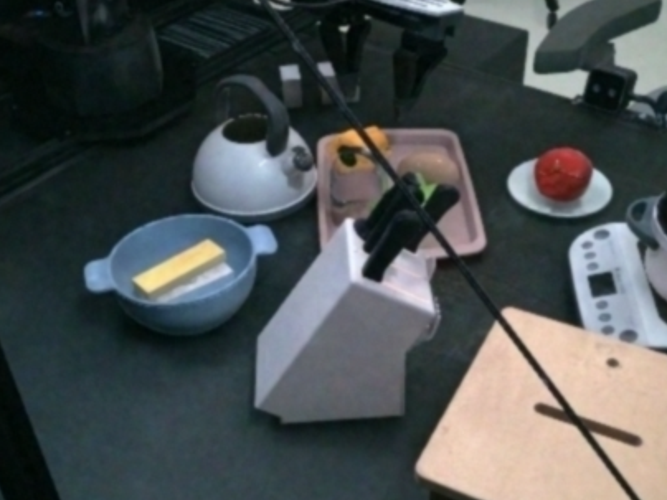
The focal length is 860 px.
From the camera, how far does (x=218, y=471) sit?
599mm

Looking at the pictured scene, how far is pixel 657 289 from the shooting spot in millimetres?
664

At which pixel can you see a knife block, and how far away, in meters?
(354, 324), 0.567 meters

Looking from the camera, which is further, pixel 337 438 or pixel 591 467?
pixel 337 438

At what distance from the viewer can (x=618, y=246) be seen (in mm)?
726

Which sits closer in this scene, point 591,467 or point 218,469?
point 591,467

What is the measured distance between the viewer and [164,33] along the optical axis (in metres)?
1.175

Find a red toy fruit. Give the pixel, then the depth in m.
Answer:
[552,179], 0.804 m

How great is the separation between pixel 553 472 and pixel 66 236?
1.751ft

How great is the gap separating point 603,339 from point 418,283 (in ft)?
0.409

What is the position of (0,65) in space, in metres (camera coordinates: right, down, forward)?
(-0.402, -0.223, 1.048)

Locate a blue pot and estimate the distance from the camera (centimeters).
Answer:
[205, 311], 66.8 centimeters

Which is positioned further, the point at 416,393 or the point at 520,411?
the point at 416,393

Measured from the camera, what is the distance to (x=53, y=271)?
77.9 cm

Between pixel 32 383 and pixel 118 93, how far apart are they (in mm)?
385

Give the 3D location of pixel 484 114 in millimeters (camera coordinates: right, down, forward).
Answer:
(170, -152, 972)

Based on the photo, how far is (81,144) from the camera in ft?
3.089

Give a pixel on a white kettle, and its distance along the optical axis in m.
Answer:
(276, 160), 0.809 m

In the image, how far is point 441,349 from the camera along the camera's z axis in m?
0.684

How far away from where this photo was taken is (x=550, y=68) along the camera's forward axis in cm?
127.9
